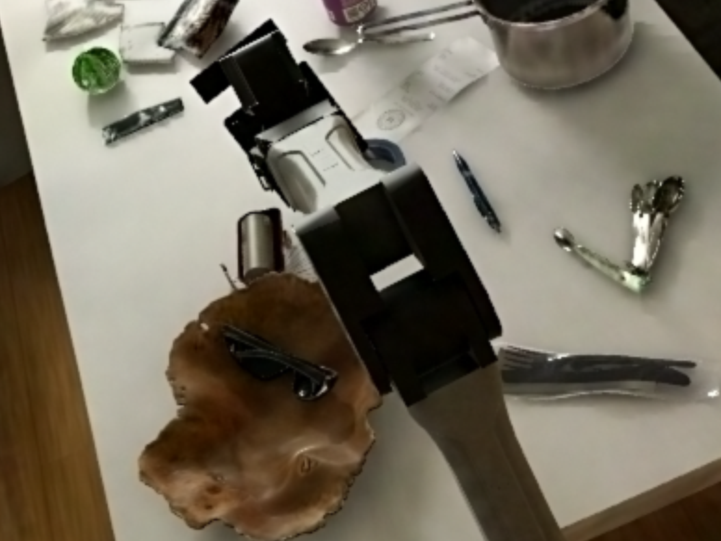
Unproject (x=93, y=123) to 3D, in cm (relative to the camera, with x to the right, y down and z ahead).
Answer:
(-34.4, -18.9, 176.5)

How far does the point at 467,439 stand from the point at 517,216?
1.921 ft

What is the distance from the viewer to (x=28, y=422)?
2.481 metres

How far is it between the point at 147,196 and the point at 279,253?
0.836 feet

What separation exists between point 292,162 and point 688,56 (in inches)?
26.66

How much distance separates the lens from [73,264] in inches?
62.99

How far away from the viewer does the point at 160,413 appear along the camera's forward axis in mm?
1410

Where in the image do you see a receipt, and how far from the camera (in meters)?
(448, 69), 1.621 meters

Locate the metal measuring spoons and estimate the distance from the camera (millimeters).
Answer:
[655,194], 1394 millimeters

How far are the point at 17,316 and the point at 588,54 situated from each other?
1.521 meters

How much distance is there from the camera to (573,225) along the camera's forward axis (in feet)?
4.634

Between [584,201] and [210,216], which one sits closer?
[584,201]

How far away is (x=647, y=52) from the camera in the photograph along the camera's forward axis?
1.545 meters

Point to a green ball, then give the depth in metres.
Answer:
[95,75], 1.767 metres

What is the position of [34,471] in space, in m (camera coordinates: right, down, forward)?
(-0.579, 0.356, 2.401)

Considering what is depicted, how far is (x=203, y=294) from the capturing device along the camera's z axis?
1.505 meters

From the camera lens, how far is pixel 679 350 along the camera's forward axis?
1.276m

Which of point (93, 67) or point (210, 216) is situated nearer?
point (210, 216)

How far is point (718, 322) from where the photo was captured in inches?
50.53

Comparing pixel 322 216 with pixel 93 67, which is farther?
pixel 93 67
